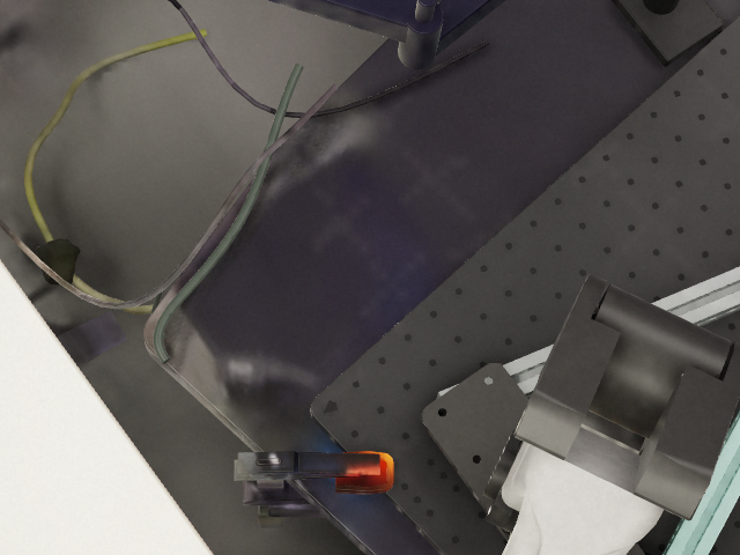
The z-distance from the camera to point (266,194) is 141 centimeters.
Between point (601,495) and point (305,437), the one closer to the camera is point (601,495).
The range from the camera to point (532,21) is 147 centimeters.
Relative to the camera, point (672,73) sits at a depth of 146 centimeters.
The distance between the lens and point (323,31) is 225 centimeters.
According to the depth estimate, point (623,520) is 89 centimeters from the camera.
